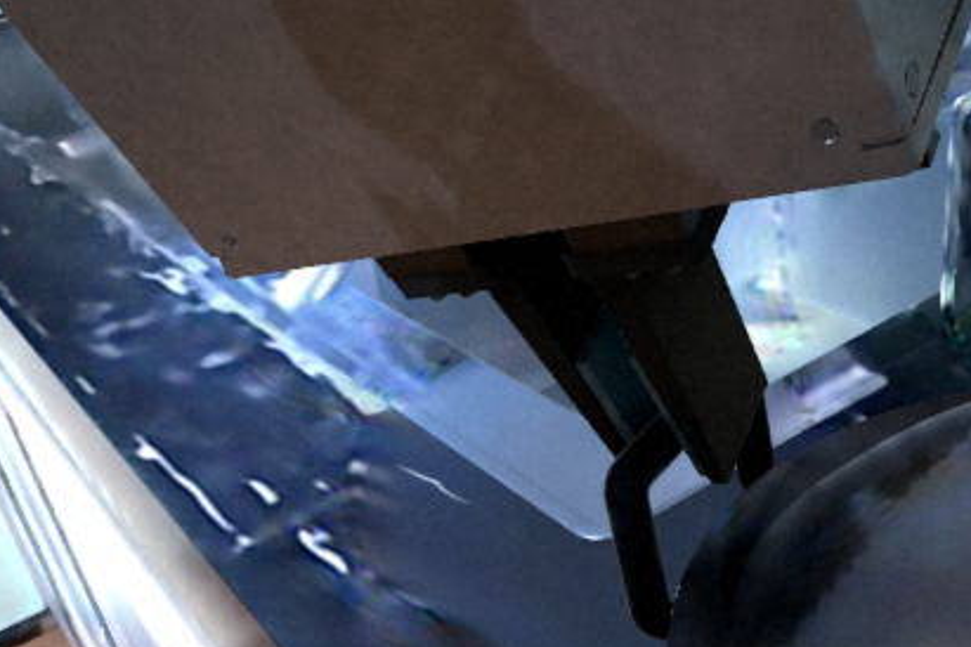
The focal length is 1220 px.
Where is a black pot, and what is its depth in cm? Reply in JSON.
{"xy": [655, 440], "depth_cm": 25.7}
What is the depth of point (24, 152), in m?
1.094
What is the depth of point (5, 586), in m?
1.798
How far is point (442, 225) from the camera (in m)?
0.224
